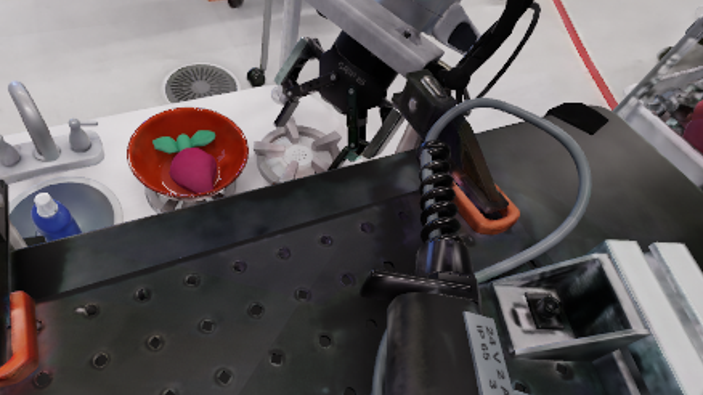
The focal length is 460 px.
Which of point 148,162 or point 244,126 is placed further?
point 244,126

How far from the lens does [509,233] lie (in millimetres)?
291

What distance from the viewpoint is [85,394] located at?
0.18 metres

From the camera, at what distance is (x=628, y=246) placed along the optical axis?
0.25 metres

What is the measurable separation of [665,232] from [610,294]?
0.390ft

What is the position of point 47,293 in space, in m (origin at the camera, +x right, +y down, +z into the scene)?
(-0.155, 0.049, 0.206)

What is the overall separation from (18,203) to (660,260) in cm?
65.9

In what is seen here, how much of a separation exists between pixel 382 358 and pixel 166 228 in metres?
0.13

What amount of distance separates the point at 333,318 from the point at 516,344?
8.7 cm

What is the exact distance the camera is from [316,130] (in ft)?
2.42

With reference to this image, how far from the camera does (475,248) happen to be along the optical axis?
27.8 cm

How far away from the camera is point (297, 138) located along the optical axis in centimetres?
70.1

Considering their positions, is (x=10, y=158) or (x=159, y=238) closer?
(x=159, y=238)

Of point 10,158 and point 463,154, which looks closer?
point 463,154

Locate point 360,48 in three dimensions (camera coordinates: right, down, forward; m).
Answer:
(0.001, -0.144, 0.465)

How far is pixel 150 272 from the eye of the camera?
218mm

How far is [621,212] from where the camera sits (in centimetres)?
33.2
